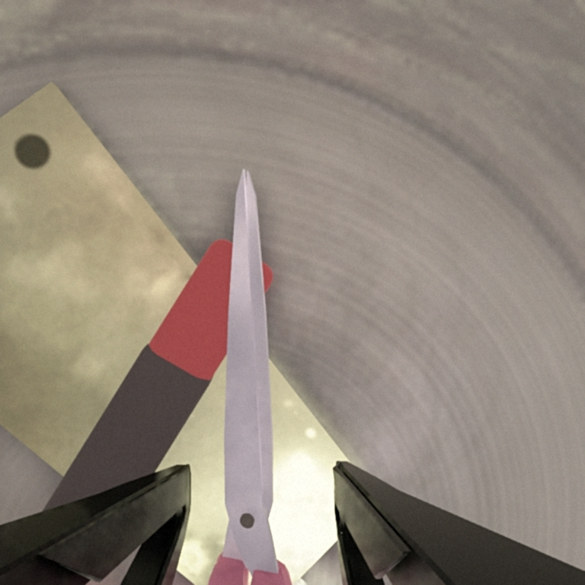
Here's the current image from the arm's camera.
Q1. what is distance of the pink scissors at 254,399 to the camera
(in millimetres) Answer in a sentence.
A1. The picture puts the pink scissors at 254,399 at a depth of 83mm.

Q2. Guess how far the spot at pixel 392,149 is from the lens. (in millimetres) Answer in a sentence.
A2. The estimated depth of the spot at pixel 392,149 from the camera is 102mm.

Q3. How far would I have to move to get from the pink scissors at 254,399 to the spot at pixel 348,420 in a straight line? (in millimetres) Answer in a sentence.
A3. Measured in 3D, the distance from the pink scissors at 254,399 to the spot at pixel 348,420 is 42mm.

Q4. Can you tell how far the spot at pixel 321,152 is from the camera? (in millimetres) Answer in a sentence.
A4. By my estimate, the spot at pixel 321,152 is 100mm from the camera.

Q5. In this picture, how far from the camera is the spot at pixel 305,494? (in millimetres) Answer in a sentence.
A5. The spot at pixel 305,494 is at a depth of 102mm.

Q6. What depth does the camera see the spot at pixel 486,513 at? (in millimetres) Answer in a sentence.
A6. Measured from the camera, the spot at pixel 486,513 is 116mm away.

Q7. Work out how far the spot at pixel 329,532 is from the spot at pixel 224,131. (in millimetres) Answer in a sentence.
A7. A string stretched from the spot at pixel 329,532 to the spot at pixel 224,131 would measure 134mm.

